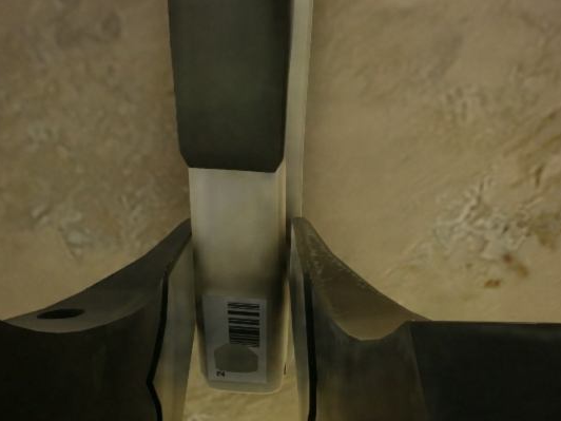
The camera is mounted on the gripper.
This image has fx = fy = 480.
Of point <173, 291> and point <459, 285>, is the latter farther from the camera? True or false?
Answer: true
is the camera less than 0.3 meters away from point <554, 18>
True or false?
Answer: true
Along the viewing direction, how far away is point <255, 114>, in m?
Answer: 0.11
